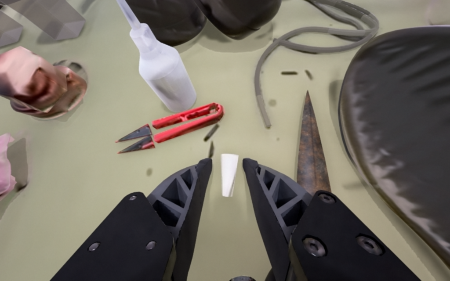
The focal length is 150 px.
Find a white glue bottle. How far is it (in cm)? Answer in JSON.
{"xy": [169, 70], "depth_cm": 11.4}
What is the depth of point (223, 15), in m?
0.143
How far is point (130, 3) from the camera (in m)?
0.143
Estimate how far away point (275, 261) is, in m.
0.057
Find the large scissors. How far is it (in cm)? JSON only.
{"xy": [313, 178], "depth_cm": 11.4}
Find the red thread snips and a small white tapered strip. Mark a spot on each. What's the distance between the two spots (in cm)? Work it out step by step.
Red thread snips: pixel (182, 129), depth ≈ 14.4 cm
Small white tapered strip: pixel (230, 170), depth ≈ 12.1 cm
Offset across the image ≈ 5.7 cm
Depth offset = 14.4 - 12.1 = 2.3 cm
Straight-line distance = √(offset across the image² + depth offset²) = √(5.7² + 2.3²) = 6.1 cm
